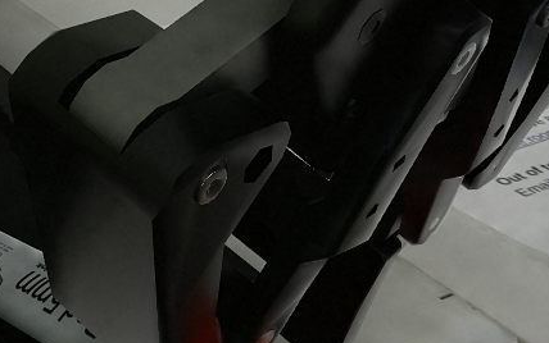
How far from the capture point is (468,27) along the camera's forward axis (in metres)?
0.154

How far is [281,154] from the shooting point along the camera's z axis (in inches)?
5.54

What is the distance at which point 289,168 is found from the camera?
0.585 ft

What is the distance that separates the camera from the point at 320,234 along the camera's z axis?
0.169 m

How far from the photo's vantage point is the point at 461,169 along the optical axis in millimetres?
199

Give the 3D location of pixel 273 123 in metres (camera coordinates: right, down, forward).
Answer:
(0.000, -0.006, 0.135)

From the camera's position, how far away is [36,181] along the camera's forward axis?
0.145m

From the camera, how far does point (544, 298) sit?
323mm

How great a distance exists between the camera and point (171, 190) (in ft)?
0.405

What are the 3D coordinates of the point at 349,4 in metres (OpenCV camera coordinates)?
(0.009, -0.020, 0.137)

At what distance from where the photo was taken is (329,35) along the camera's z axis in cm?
13.8

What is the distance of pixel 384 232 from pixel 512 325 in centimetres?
10.2

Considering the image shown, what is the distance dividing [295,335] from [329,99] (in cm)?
10.5

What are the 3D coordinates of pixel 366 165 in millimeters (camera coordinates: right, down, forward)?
(13, -1, 163)
